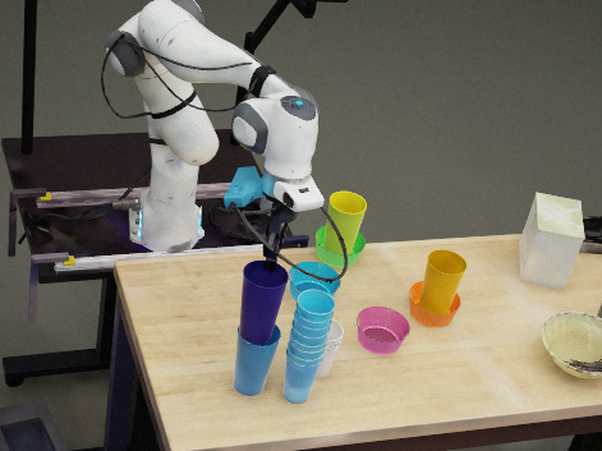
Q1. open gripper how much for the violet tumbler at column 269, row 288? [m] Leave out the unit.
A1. 0.08

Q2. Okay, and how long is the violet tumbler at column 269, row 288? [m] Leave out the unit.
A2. 0.15

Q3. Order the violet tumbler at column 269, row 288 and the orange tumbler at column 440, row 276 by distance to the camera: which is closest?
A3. violet tumbler

